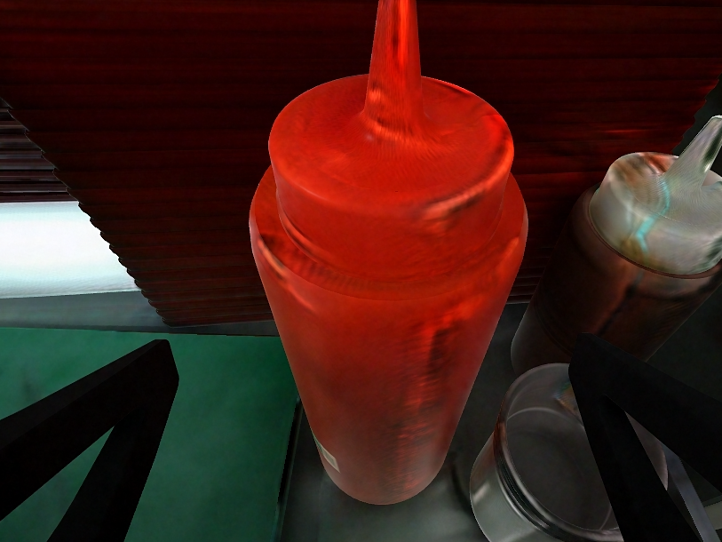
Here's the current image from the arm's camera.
The off-center distance of point (591, 210) from the gripper centerline is 9.5cm right.
The alignment correction needed for point (363, 41) in the gripper's own frame is 0.4cm left and 6.7cm up.
The arm's lateral step to align the jaws with the brown sauce bottle is 10.4cm right.
Along where the gripper points, the separation between its tips and the brown sauce bottle is 5.9cm.
Along the tool axis, point (363, 41) sits beyond the tool tip by 9.2cm.
Point (591, 210) lies ahead of the gripper tips, along the gripper axis, by 8.7cm.
